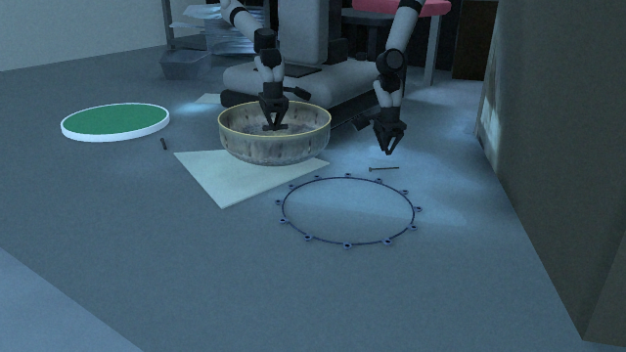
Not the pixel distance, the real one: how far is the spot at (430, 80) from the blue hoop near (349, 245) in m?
I get 1.49 m.
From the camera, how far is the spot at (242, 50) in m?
I'd say 2.48 m.
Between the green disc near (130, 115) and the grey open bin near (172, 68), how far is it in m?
Estimated: 0.64 m.
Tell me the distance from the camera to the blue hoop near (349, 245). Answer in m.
Roughly 0.94 m from the viewpoint.
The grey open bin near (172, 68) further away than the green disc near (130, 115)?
yes
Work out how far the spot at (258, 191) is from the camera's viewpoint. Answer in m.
It's roughly 1.17 m from the lens.
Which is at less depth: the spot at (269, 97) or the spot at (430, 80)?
Closer: the spot at (269, 97)
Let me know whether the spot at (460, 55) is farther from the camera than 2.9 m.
no
